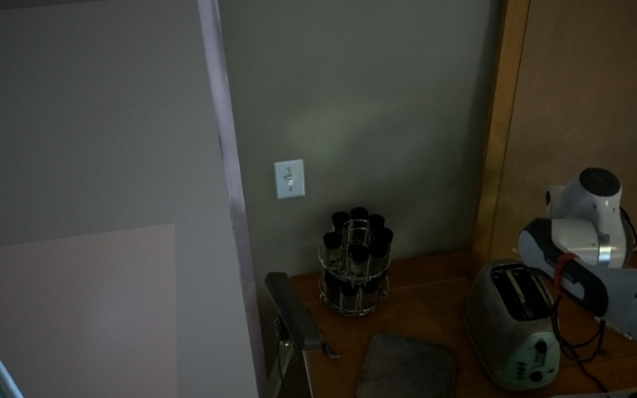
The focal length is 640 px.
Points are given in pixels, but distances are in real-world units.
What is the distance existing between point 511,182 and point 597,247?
0.463m

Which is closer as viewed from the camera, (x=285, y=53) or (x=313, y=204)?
(x=285, y=53)

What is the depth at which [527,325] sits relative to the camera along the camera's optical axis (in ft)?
4.423

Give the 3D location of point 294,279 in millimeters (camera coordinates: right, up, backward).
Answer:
(-63, -215, -1714)

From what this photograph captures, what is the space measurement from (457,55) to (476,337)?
2.120 ft

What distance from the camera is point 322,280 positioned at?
5.599 ft

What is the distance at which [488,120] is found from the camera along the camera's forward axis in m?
1.414

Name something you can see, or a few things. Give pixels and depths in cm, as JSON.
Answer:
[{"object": "toaster", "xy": [491, 319], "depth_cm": 140.9}]

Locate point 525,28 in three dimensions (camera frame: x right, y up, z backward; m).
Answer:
(0.415, 0.342, -1.281)

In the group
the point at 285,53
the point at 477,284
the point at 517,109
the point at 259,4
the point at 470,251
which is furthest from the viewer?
the point at 470,251

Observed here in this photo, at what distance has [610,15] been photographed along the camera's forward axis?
1294mm

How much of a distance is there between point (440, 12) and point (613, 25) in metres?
0.361

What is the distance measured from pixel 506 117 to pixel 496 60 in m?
0.137

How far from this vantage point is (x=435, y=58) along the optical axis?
1.349 meters

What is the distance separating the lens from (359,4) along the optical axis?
4.063ft

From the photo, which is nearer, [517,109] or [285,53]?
[285,53]

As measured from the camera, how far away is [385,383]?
1.449 meters

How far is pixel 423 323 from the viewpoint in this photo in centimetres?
158.8
